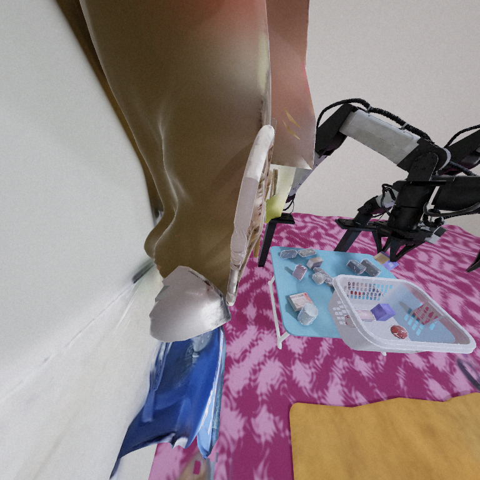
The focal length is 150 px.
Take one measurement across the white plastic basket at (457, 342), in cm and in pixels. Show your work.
Actual size ≈ 21.9 cm
Opposite edges: (400, 353), (405, 280)
Size in the image = √((405 - 400)² + (353 - 280)²) = 73 px
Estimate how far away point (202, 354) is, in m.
0.426
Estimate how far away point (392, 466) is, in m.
0.421
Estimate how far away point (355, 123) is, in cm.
39.7
